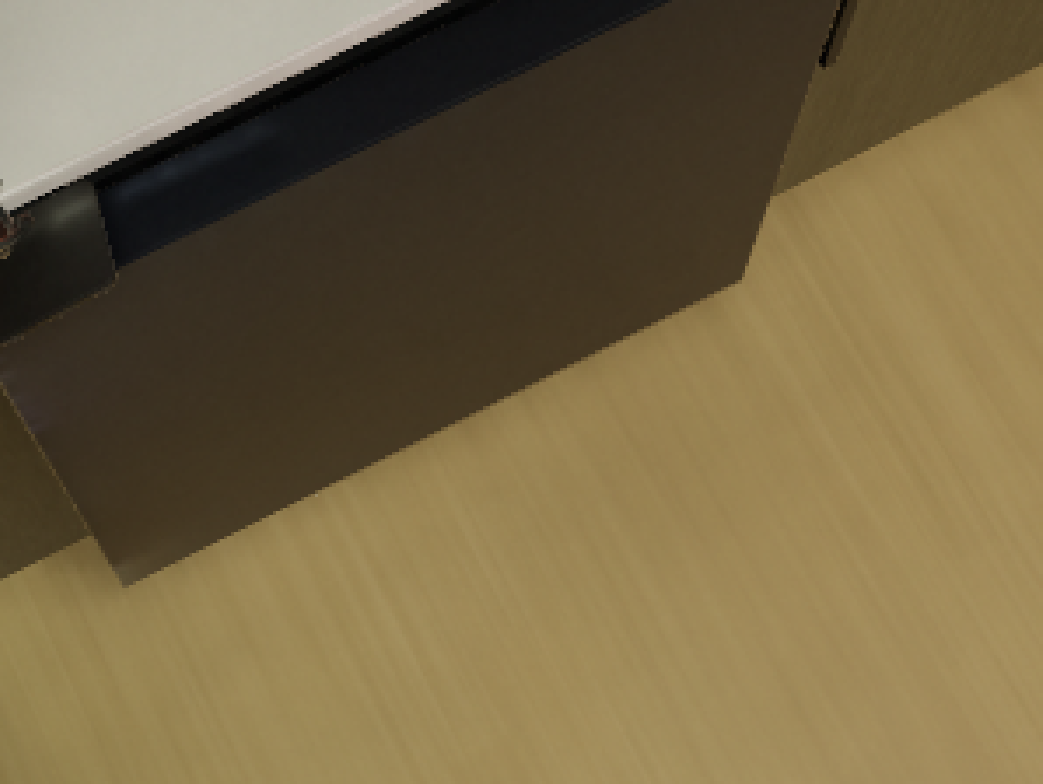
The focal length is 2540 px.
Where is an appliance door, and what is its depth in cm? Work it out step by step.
Pixel: (491, 131)
Opposite edges: (28, 432), (829, 31)
Span in the image = √((829 - 28)² + (432 - 31)²) = 896 px
Actual span ≈ 59.8 cm
Distance = focal length · actual span / span in the image = 2540 · 59.8 / 896 = 169.5 cm
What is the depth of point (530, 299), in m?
1.952
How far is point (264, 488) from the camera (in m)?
2.078
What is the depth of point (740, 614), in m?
2.197
